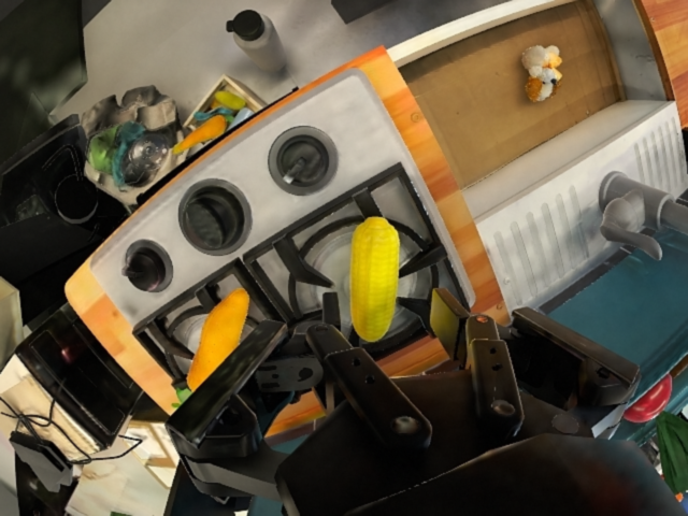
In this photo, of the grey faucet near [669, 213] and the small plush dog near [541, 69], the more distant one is the small plush dog.
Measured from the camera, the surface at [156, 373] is 30.5 cm away.
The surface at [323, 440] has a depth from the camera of 7.1 cm.
